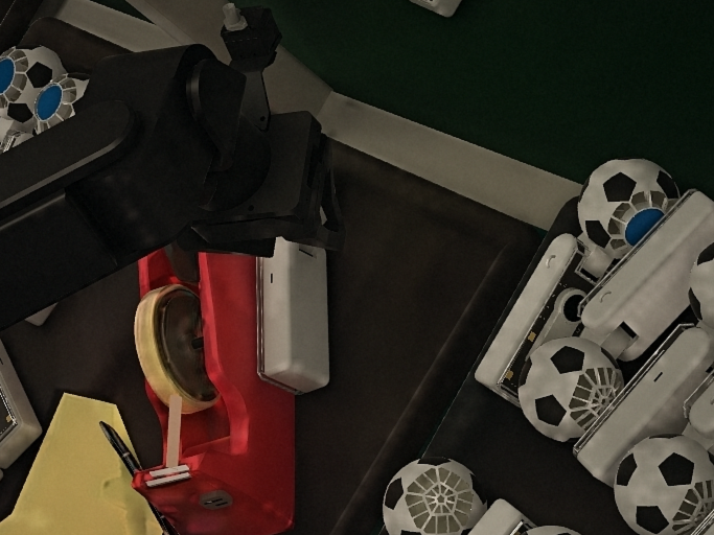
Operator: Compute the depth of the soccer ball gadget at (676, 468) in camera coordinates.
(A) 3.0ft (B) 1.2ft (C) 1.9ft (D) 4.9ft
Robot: D
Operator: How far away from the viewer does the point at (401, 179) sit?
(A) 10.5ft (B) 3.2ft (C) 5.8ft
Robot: C
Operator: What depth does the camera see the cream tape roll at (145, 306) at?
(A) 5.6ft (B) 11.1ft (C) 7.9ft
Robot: A
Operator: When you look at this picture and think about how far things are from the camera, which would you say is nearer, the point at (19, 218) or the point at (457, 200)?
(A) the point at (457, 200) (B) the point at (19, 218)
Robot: B
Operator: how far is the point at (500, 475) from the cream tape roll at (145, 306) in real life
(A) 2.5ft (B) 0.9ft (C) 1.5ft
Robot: B
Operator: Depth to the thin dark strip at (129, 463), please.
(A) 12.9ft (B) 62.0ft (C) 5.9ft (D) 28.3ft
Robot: C
